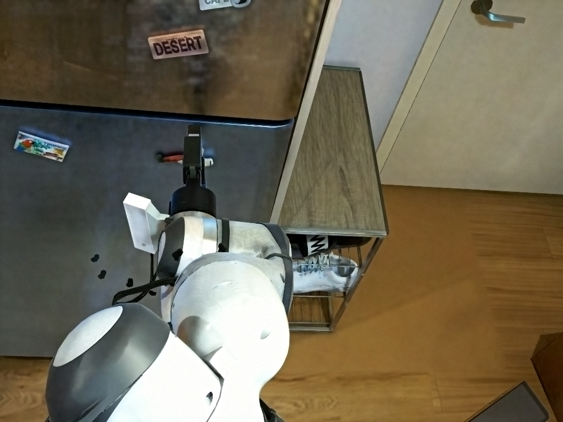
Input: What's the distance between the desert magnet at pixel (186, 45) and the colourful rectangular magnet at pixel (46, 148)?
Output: 1 foot
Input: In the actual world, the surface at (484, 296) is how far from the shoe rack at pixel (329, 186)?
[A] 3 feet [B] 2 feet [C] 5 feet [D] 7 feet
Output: [A]
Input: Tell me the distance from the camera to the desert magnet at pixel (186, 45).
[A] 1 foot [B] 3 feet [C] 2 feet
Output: [B]
